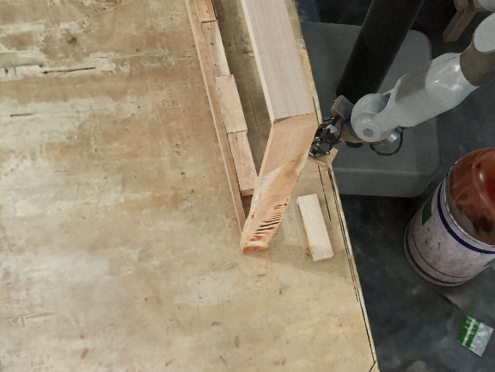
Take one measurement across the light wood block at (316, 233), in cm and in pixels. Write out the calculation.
Actual span ≈ 16.0 cm
Edge pixels: (306, 195), (323, 259)
Span in pixels = √((323 − 306)² + (259 − 195)²) = 66 px
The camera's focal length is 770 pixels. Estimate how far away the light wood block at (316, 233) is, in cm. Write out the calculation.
Distance from the camera = focal length × actual span / span in pixels = 770 × 16.0 / 66 = 186.7 cm
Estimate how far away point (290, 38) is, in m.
1.29
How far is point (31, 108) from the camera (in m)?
1.86
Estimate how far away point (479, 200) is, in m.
2.14
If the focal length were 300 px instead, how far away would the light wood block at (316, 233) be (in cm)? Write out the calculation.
Distance from the camera = focal length × actual span / span in pixels = 300 × 16.0 / 66 = 72.7 cm
